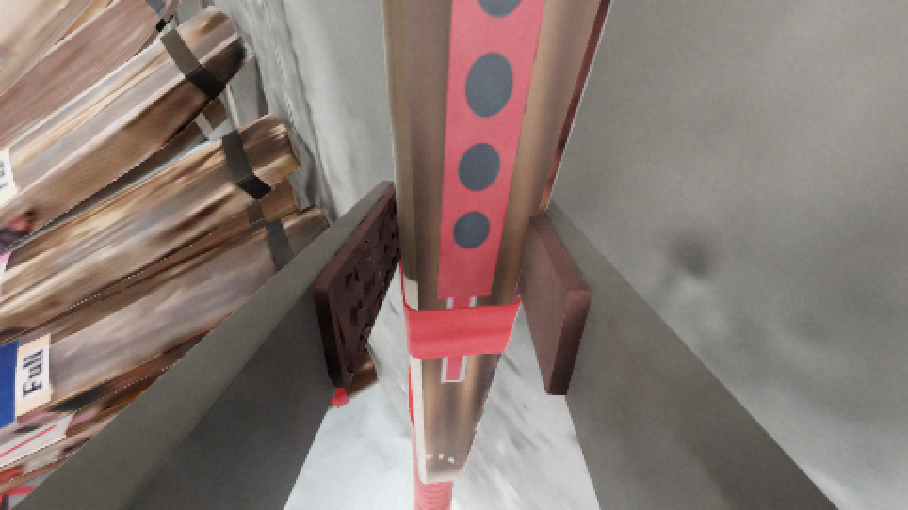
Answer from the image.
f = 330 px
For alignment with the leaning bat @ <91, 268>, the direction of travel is left.
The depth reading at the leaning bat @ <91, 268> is 33.1 centimeters.
